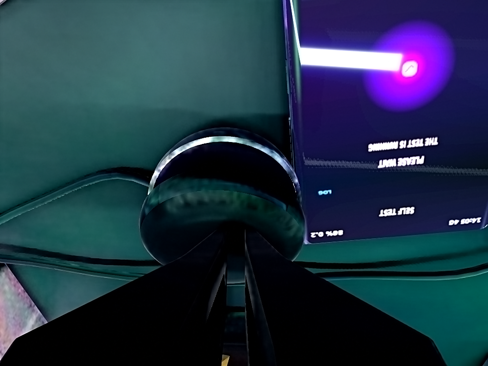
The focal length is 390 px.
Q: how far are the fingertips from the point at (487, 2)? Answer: around 10.1 centimeters
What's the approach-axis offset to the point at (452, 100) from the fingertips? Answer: around 2.3 centimeters
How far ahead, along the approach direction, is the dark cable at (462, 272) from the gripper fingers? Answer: around 3.0 centimeters
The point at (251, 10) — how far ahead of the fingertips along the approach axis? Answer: around 3.1 centimeters
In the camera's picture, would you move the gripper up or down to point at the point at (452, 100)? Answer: up
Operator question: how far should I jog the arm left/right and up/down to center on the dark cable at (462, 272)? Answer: right 9.3 centimeters, then down 3.3 centimeters
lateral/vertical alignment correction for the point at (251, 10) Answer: right 0.5 centimeters, then up 6.6 centimeters
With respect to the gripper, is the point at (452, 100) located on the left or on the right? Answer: right
